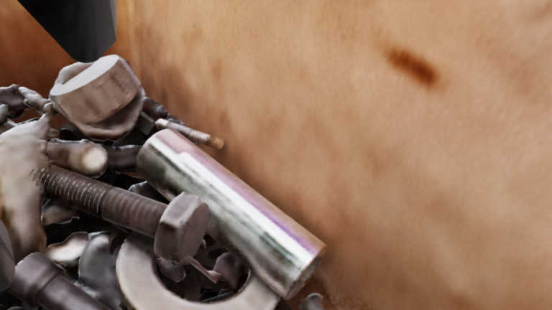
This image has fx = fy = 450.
<question>How far is the spot at pixel column 76, row 254 from me, looking through this camera? (in cm) Tell me briefly.</question>
<answer>Roughly 13.0 cm.</answer>
<question>What is the distance between the dark hex bolt at column 160, row 222 and the shiny metal sleeve at column 165, row 150, measured point to point? (in cm) Tell me briefly.</question>
<answer>Roughly 3.1 cm.</answer>
<question>Estimate, in the real 3D scene, the distance from the spot at pixel column 325, row 47 to the large hex plug at column 106, row 86. (in cm) Tell me briefly.</question>
<answer>roughly 7.1 cm</answer>
